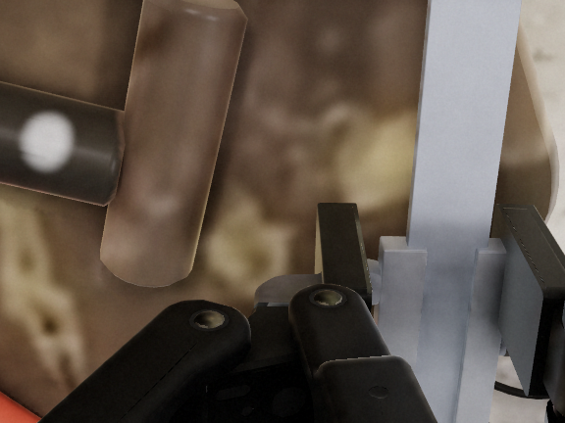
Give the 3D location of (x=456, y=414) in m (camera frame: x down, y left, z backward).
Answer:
(0.044, -0.037, -0.181)

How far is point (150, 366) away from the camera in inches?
4.61

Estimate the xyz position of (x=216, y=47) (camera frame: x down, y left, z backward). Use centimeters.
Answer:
(-3.2, 1.3, -16.4)

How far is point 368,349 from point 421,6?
0.089 meters

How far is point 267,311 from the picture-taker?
0.457 feet

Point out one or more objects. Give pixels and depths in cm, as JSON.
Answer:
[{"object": "hammer", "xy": [193, 57], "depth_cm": 16.3}]

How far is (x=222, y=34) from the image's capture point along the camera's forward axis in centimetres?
16.3

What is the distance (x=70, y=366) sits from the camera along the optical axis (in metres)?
0.217

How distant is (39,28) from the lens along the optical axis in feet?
0.595

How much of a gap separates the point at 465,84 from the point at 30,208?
105 millimetres

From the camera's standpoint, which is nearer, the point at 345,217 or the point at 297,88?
the point at 345,217

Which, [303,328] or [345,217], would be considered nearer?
[303,328]

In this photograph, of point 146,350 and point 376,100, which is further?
point 376,100

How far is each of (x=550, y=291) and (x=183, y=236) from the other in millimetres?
78

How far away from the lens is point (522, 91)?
0.189 m

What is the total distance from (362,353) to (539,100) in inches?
3.96

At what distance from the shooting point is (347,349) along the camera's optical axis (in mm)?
120

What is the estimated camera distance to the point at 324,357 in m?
0.117
